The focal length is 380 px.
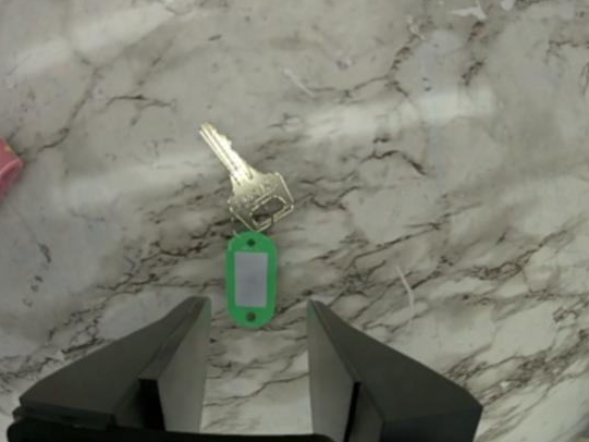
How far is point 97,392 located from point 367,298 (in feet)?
0.467

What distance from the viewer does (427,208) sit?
17.0 centimetres

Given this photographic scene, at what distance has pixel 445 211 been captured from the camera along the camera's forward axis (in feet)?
0.564

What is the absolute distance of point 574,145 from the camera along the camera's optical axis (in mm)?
167

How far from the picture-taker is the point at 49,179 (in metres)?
0.149

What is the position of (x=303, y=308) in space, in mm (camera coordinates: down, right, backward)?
(42, 4, -182)

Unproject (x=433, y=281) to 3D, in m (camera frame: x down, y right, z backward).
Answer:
(0.030, 0.070, -0.184)

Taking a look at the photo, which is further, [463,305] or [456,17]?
[463,305]

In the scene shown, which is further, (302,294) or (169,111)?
(302,294)

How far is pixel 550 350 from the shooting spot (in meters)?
0.213

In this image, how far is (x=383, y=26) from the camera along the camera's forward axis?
5.61 inches

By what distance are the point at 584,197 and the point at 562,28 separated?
93 mm

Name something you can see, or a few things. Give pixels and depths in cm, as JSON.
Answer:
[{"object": "green key tag", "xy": [246, 258], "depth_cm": 16.6}]

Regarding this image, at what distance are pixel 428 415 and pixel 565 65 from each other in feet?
0.613

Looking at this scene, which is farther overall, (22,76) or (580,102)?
(580,102)

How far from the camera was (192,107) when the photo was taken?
0.481ft

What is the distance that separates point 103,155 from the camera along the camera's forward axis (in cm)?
14.9

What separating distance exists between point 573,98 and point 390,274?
13.7 centimetres
